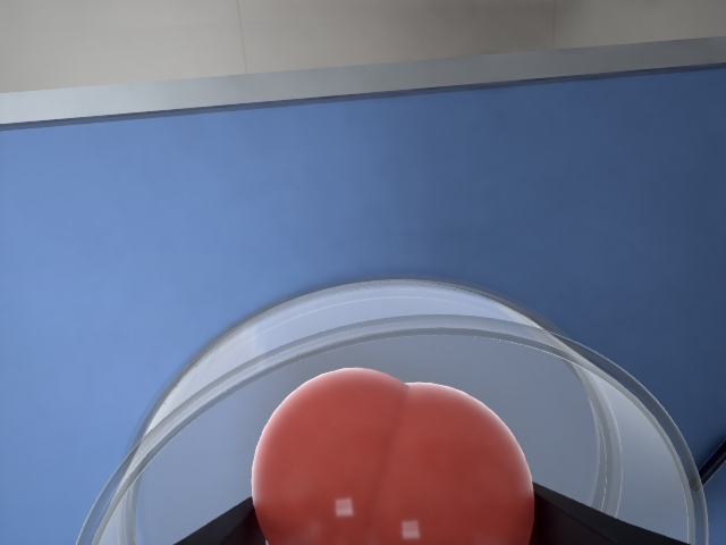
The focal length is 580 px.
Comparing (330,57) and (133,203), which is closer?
(133,203)

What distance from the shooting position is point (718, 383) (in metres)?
0.150

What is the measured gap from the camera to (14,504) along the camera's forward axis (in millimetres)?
131

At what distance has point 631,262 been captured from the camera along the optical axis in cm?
13.5

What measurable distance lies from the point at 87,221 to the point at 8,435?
5.2 centimetres

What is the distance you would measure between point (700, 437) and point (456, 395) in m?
0.089

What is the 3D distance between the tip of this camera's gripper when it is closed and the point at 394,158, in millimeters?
73

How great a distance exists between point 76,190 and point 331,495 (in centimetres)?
7.5

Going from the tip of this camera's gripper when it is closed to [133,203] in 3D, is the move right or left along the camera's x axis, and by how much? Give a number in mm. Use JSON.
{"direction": "left", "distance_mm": 51}

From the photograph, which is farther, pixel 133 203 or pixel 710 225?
pixel 710 225

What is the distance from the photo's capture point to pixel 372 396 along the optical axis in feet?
0.337

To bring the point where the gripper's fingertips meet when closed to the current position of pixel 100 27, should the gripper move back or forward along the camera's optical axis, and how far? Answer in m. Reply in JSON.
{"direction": "forward", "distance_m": 0.651}

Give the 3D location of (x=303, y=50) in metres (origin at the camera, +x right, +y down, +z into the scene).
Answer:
(-0.083, -0.310, 0.814)

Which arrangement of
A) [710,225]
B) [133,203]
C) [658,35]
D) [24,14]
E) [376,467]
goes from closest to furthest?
[376,467], [133,203], [710,225], [24,14], [658,35]

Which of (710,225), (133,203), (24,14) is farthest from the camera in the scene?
(24,14)

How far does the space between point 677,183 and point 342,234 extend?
7.7cm

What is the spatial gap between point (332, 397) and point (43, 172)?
0.228ft

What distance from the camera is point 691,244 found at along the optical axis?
0.136m

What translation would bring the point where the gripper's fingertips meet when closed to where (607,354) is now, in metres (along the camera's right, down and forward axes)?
(0.054, -0.030, 0.023)

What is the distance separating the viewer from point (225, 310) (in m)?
0.125

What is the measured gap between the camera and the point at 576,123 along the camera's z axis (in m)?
0.123

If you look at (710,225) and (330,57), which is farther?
(330,57)

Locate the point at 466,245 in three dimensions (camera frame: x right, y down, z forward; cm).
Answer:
(2.3, -0.6, 12.8)

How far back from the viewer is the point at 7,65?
0.767 m

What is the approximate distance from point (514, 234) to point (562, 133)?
2.3cm

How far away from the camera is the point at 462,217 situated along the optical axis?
12.6 cm

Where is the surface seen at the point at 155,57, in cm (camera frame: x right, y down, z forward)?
(-28.1, -29.1, 79.0)
